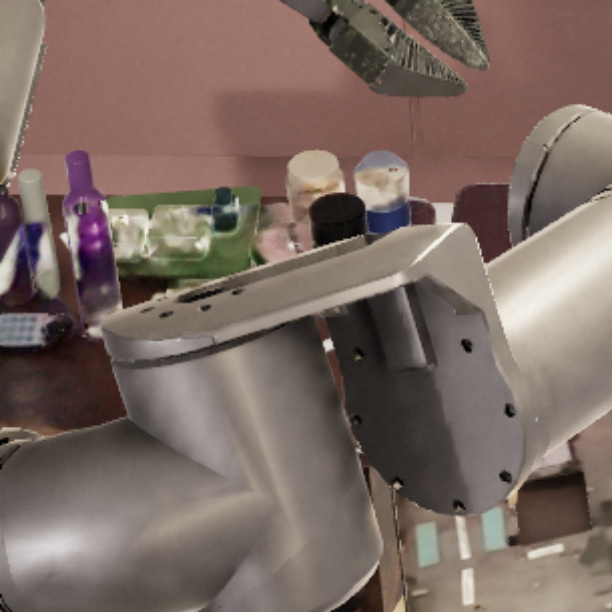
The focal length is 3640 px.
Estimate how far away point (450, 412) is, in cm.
136.8
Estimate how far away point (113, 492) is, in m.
1.312
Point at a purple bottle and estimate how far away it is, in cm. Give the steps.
Location: (85, 269)
Opposite edges: (69, 248), (112, 242)
Size in pixels = √((112 - 69)² + (248 - 242)²) = 43 px
True size ≈ 3.6 cm
Distance from the camera = focal length × true size / size in pixels = 3640 × 3.6 / 43 = 304.7 cm
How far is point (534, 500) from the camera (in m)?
2.663
